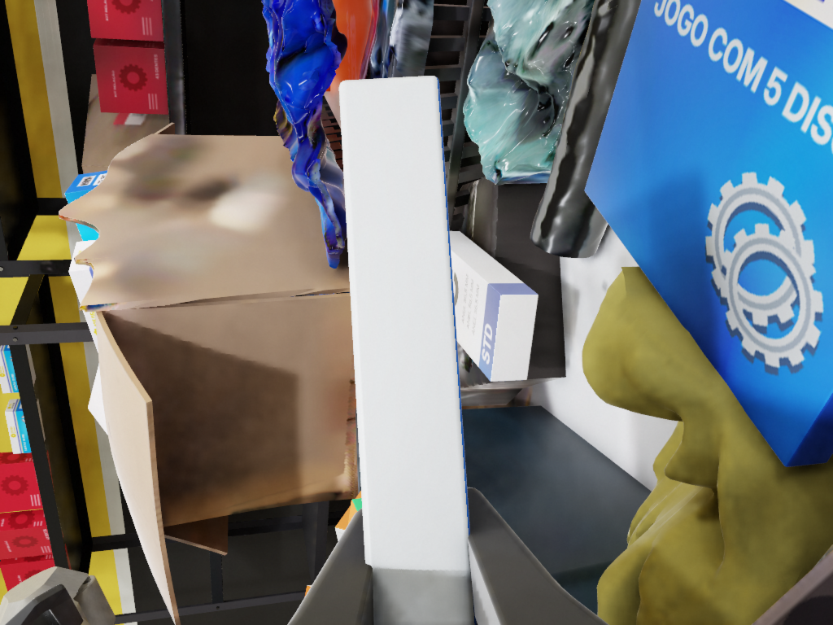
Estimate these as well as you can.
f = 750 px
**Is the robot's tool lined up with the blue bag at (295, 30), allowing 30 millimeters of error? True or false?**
False.

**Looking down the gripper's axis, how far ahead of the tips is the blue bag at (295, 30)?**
About 416 millimeters.

